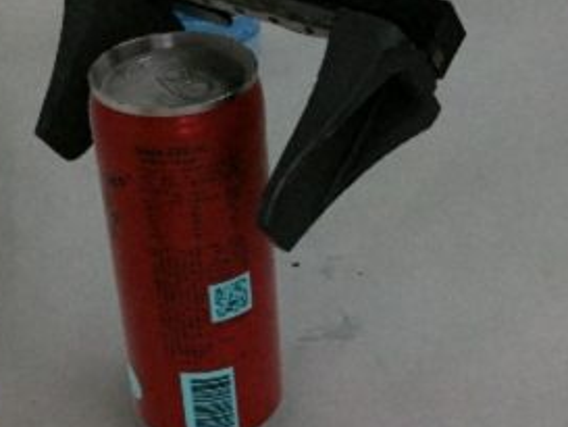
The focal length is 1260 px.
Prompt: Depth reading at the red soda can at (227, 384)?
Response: It's roughly 44.8 centimeters from the lens.

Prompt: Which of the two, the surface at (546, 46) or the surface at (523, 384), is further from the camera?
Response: The surface at (546, 46) is deeper.

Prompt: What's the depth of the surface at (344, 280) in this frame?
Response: The camera is 55.6 centimeters from the surface at (344, 280).

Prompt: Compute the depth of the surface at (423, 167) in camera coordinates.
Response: The camera is 63.0 centimeters from the surface at (423, 167).

